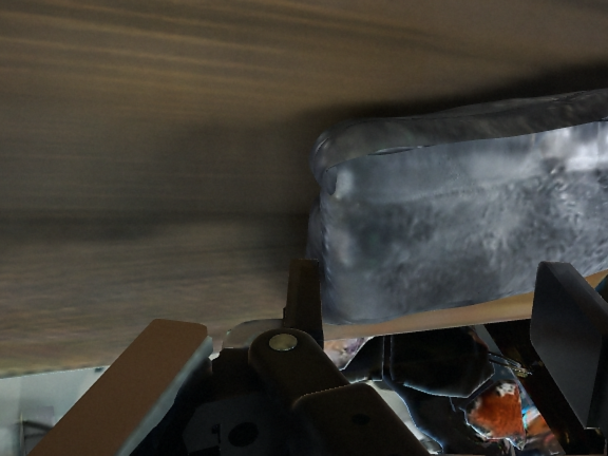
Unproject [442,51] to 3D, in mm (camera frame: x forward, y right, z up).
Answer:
(194, 40, 51)

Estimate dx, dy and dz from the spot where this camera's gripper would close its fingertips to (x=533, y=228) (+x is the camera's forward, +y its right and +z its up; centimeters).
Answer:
(3.1, 3.9, 1.6)

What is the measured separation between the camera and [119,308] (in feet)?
0.75

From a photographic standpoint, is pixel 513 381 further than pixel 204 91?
Yes

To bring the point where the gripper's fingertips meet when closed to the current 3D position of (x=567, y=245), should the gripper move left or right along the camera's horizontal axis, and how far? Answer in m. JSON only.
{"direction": "right", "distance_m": 0.051}

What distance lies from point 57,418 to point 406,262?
155.1 cm

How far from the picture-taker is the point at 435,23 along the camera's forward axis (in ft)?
0.61

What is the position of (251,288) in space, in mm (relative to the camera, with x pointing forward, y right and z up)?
(245, -19, -22)

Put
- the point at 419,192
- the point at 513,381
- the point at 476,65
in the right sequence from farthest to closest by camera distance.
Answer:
the point at 513,381
the point at 476,65
the point at 419,192

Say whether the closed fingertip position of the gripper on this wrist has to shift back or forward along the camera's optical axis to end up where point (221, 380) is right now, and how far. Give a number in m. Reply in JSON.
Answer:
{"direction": "back", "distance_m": 0.052}

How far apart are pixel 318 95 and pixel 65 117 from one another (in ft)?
0.22

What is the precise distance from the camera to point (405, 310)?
203 mm

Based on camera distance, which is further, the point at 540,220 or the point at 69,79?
the point at 540,220

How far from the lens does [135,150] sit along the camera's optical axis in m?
0.18

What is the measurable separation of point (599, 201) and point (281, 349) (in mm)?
126

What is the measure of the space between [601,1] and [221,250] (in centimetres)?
14.1

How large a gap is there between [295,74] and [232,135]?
25 millimetres

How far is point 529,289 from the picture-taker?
216 millimetres

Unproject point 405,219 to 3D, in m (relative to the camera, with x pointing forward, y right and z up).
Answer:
(0.182, 0.027, 0.002)

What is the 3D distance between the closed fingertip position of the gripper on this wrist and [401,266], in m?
0.02

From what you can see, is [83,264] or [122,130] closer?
[122,130]

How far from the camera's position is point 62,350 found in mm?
233

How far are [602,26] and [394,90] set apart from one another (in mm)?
71

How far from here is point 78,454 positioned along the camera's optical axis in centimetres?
8.5

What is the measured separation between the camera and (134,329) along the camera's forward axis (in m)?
0.24

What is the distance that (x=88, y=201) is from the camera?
18.9cm

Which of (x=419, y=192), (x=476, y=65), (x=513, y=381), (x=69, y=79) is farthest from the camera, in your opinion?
(x=513, y=381)
